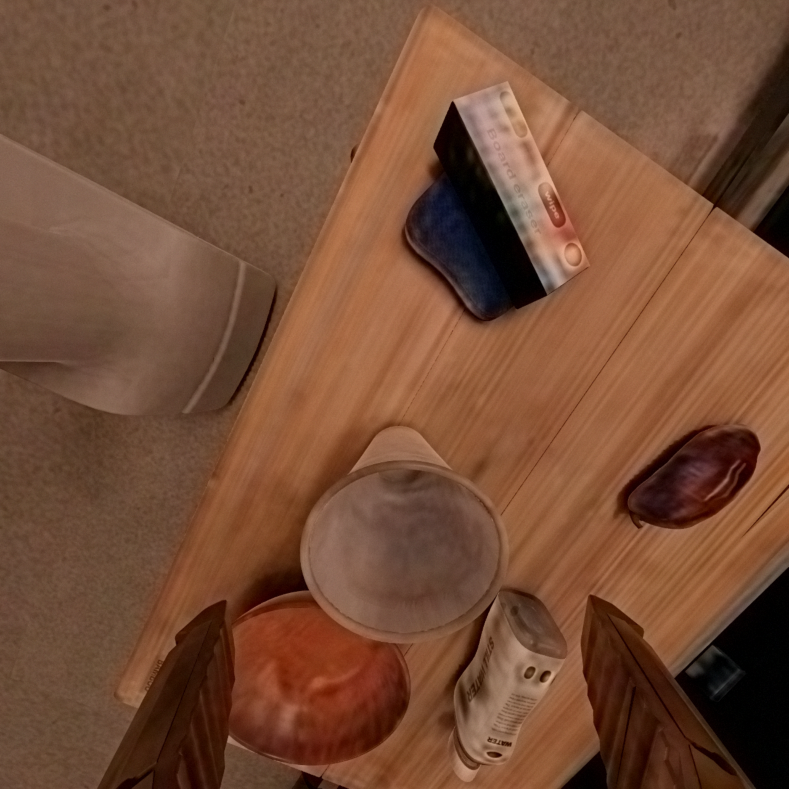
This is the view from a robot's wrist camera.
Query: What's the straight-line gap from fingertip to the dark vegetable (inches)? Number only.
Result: 11.8
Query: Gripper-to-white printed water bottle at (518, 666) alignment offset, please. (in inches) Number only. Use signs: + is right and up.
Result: 4.4, -7.2
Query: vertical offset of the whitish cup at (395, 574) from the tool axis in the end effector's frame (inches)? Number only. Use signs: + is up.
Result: -1.4
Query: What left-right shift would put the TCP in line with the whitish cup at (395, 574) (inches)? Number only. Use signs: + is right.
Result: -0.2
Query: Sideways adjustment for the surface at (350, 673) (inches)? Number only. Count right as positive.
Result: -2.3
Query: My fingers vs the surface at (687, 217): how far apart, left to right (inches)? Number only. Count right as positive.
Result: 10.0
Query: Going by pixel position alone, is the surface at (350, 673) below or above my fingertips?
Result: below
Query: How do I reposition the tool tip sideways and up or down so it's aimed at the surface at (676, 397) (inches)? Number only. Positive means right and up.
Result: 10.9, 2.6
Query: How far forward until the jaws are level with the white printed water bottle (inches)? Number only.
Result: 3.4
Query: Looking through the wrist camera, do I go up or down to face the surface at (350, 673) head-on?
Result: down
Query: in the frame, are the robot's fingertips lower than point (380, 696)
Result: no
